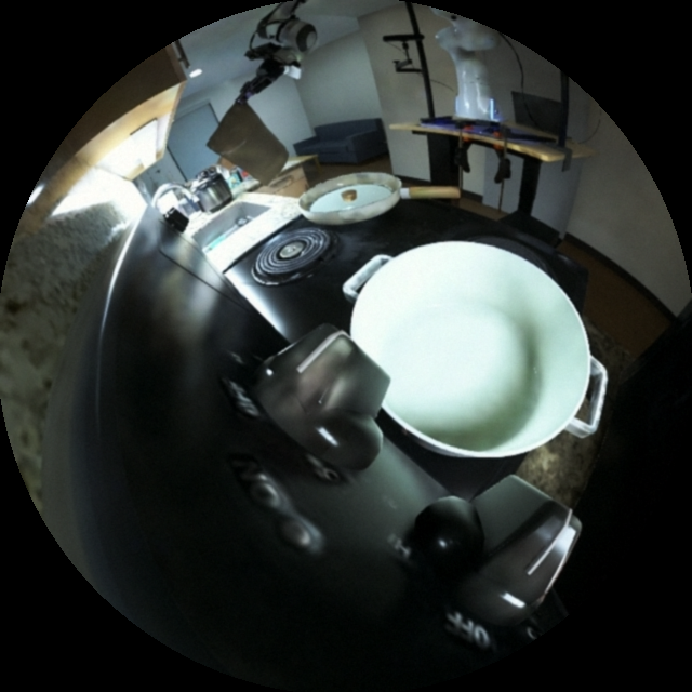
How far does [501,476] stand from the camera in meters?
0.206

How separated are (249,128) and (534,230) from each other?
1603mm

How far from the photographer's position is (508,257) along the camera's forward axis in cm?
23.6

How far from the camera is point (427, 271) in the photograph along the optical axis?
0.964 ft

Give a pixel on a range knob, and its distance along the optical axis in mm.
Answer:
(533, 530), 27 mm

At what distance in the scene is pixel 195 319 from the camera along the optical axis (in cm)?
7.4

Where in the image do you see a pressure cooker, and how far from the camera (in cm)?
[216, 195], 113.5 cm

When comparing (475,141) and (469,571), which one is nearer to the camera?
(469,571)

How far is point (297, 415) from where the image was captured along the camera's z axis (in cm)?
5.7

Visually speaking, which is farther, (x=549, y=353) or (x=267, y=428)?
(x=549, y=353)

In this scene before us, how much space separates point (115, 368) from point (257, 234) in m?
0.934

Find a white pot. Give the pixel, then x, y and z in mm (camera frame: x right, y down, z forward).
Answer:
[463,323], at (167, -32, 315)

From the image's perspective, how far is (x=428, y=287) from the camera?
1.029 ft

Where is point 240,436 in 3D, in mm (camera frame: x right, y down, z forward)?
(-20, 17, 41)

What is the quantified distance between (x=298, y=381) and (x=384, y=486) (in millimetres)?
42

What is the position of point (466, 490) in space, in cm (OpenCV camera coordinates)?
(13.7, 16.4, 21.6)

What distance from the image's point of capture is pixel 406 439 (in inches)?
10.54

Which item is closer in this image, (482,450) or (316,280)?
(482,450)

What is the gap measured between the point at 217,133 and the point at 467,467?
901mm

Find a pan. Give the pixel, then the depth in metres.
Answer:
(441, 193), 0.449 metres

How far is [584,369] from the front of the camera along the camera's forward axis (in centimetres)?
14.5
